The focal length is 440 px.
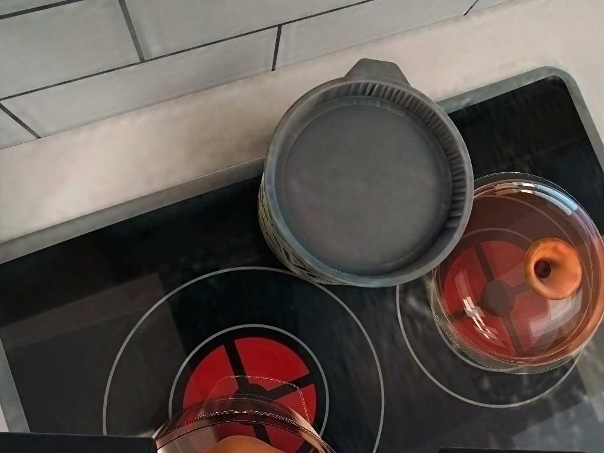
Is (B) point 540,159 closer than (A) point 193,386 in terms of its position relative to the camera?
No

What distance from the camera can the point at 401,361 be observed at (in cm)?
18.3

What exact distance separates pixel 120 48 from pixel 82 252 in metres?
0.08

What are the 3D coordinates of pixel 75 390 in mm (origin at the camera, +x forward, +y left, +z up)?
(164, 84, -61)

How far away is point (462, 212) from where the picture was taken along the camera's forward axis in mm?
137

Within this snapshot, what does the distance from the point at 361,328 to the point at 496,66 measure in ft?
0.46

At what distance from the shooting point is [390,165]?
0.14 meters

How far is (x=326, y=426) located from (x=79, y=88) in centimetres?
15.6

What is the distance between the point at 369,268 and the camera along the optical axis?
13.9 cm

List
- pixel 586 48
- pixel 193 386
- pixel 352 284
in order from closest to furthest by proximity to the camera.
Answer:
1. pixel 352 284
2. pixel 193 386
3. pixel 586 48

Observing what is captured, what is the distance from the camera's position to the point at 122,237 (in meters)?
0.17

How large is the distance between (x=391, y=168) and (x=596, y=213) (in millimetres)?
125

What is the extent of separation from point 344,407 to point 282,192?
0.10 m

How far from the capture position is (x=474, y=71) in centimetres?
21.0

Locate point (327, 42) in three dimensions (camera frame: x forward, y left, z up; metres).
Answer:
(0.188, -0.011, 0.078)

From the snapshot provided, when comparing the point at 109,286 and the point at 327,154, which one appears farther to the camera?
the point at 109,286

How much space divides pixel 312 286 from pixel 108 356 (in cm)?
8.3

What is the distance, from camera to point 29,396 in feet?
0.53

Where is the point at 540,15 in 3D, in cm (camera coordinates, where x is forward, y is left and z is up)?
(21.9, -11.8, 10.5)

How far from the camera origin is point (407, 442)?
17.9 cm

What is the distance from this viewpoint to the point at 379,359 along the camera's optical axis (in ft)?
0.60

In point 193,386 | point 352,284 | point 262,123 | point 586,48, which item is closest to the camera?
point 352,284

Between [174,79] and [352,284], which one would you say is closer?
[352,284]
